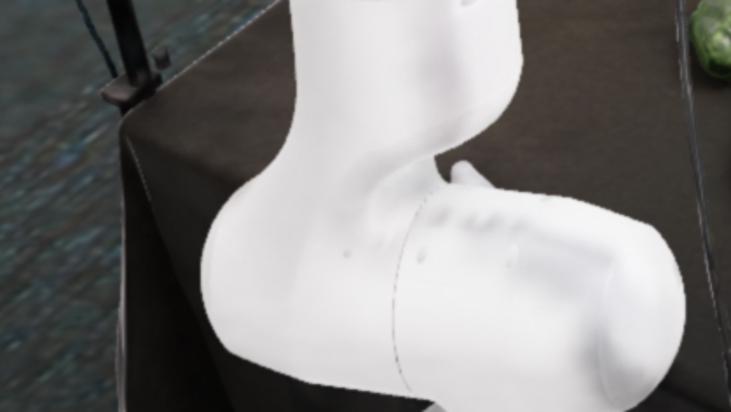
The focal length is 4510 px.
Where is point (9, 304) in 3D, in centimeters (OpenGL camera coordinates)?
(-28.3, -7.8, -359.4)

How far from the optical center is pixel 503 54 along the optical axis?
2.191m

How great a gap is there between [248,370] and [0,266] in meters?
0.779

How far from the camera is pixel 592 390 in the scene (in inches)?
87.37

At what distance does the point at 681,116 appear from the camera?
8.828 feet

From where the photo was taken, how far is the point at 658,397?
253.0 centimetres

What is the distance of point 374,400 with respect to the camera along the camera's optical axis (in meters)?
2.778

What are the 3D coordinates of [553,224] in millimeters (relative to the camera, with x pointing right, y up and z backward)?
(93, -9, -2227)

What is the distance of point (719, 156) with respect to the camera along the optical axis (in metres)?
2.654

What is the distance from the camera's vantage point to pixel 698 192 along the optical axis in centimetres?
218.3

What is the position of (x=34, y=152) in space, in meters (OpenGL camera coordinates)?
(-0.275, 0.044, -3.744)

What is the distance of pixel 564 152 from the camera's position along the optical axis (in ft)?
8.813

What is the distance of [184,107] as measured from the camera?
2.799 m
